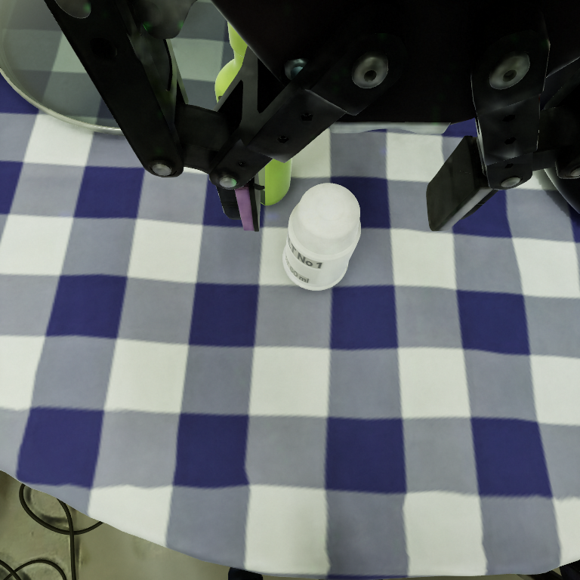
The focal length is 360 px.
The white bottle at (322, 246) has a depth from the camera of 18.1 centimeters.
Comparing point (185, 117) with point (29, 421), the object at greater depth is point (29, 421).
The estimated depth of point (500, 372) from the camera is 22.7 centimeters.
Measured in 3D, the distance from point (368, 325) to point (374, 53) is 18.5 centimeters.
Looking through the camera, point (374, 53) is about 6.2 centimeters away.
The image puts point (368, 325) at a depth of 23.2 centimeters.
